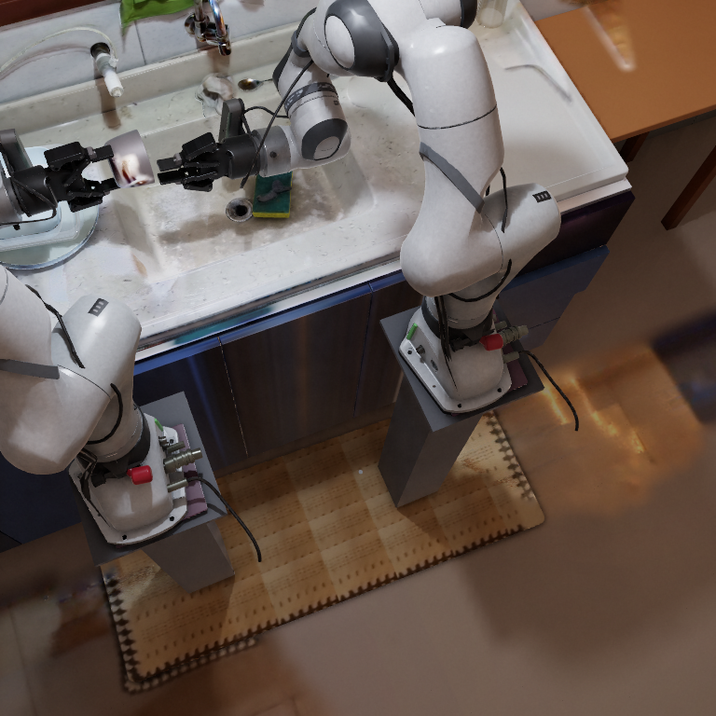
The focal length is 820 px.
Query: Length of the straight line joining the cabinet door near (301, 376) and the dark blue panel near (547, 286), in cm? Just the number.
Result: 61
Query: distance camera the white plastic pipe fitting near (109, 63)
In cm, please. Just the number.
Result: 155
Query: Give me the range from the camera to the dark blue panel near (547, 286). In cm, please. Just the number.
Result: 190
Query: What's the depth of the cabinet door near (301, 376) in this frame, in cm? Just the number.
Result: 182
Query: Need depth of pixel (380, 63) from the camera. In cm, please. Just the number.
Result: 106
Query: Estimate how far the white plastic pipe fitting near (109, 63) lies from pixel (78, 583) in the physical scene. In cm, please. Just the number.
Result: 135
